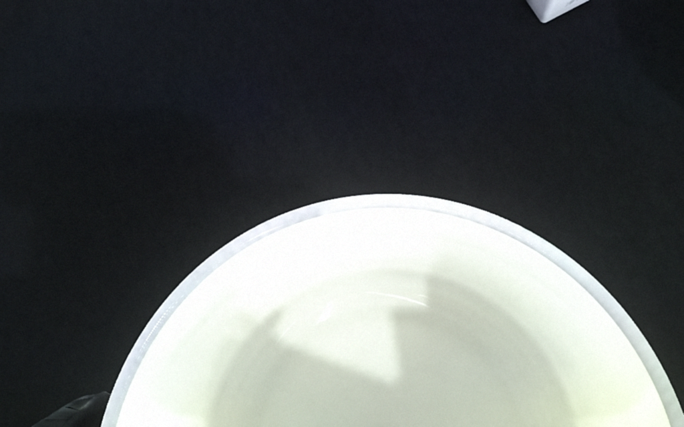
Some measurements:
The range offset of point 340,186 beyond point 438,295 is 5.5 cm.
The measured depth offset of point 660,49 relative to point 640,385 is 13.1 cm.
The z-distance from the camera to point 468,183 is 23.0 cm.
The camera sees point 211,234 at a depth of 23.2 cm.
